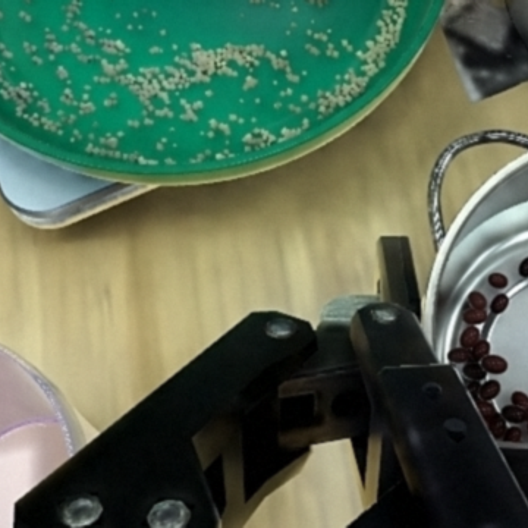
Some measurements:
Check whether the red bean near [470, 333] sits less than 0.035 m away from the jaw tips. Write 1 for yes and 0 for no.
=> 0
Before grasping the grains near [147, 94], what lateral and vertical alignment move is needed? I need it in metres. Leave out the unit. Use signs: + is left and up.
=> [+0.10, +0.02]
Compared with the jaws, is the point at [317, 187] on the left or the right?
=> left
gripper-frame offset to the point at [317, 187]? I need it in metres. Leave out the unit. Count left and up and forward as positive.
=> [+0.04, -0.01, +0.09]
